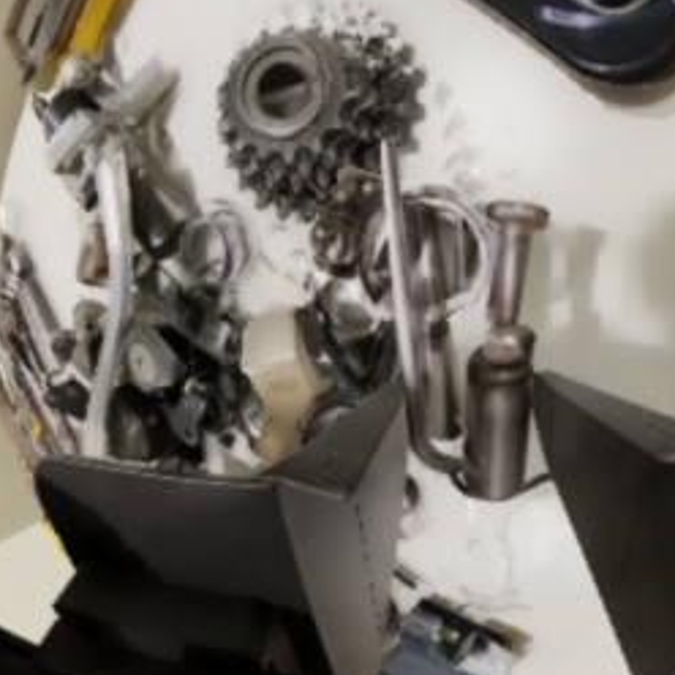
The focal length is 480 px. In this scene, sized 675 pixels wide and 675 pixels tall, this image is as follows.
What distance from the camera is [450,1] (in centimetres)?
14.6

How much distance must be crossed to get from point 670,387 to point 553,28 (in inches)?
5.22

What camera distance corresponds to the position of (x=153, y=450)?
0.737ft

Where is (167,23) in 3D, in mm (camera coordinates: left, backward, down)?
(103, -219, -166)

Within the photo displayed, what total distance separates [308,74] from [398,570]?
0.238 meters

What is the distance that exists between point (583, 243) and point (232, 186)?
159 mm

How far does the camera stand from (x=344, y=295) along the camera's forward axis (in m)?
0.205

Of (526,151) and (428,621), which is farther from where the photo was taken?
(428,621)

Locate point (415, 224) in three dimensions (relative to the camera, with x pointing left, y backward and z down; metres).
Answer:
(-0.017, -0.105, -0.025)

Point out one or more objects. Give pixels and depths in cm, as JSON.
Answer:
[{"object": "grey freewheel cassette", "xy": [317, 74], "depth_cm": 14.9}]

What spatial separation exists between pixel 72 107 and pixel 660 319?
0.939ft

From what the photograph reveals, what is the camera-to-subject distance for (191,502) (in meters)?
0.040

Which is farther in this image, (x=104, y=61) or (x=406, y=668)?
(x=104, y=61)

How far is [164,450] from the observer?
23.0 cm

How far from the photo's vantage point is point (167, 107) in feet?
0.760

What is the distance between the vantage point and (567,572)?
193 millimetres

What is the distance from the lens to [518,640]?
8.66 inches

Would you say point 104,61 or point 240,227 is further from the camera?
point 104,61
